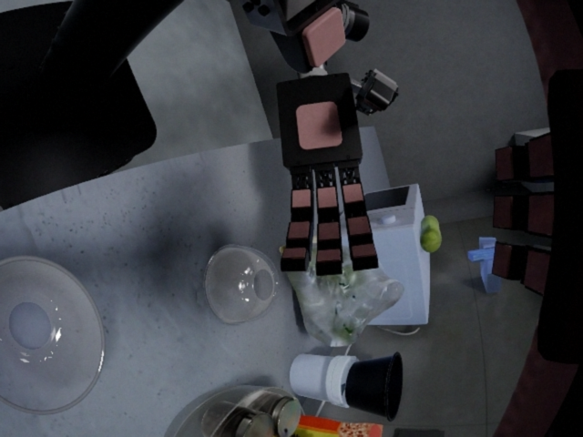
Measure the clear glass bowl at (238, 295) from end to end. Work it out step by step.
Actual span ≈ 12.3 cm
Endpoints: (233, 243), (248, 322)
Apparent span = √((248 − 233)² + (322 − 243)²) = 80 px
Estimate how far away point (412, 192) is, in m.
0.841
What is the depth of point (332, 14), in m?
0.084
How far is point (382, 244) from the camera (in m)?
0.623
